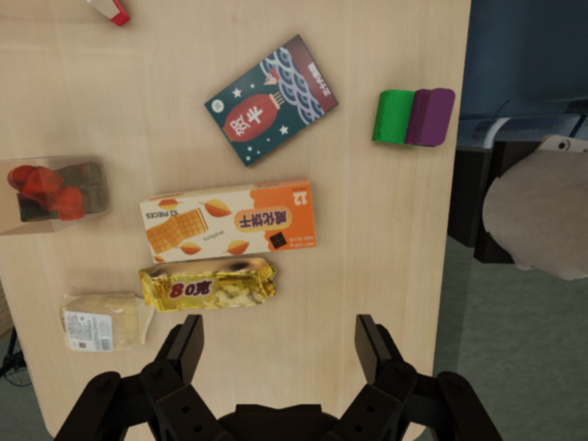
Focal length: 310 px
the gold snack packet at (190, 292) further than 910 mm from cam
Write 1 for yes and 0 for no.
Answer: 0
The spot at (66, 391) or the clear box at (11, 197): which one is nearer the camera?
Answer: the clear box at (11, 197)
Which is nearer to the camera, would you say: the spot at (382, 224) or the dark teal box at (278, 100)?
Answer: the dark teal box at (278, 100)
